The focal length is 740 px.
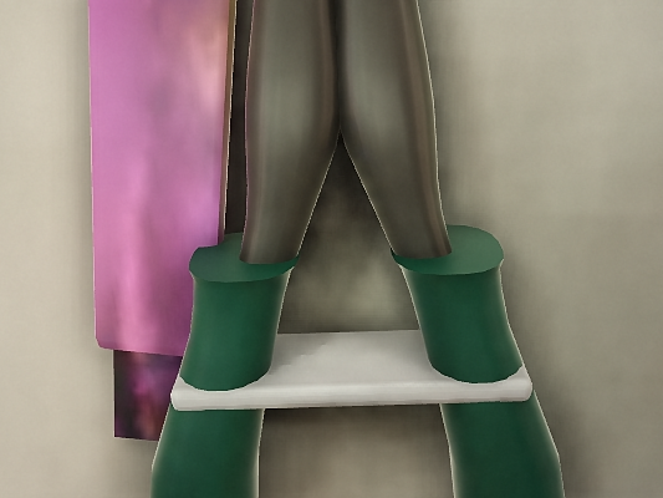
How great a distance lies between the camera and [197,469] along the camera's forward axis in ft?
0.28

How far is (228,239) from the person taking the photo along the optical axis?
0.09m

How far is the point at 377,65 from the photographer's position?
70mm

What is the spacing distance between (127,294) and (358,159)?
0.108ft

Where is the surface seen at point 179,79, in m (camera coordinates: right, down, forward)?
(-0.016, -0.018, 0.077)

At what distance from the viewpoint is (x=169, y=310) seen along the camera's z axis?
8.8 centimetres

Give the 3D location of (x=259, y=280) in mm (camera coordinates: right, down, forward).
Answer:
(-7, 3, 76)

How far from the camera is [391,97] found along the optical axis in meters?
0.07

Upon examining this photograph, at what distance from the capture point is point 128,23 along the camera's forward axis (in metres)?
0.07

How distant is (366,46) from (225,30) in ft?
0.05

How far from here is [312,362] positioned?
0.281 ft

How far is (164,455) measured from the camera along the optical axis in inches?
3.41

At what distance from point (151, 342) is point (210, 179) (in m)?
0.02
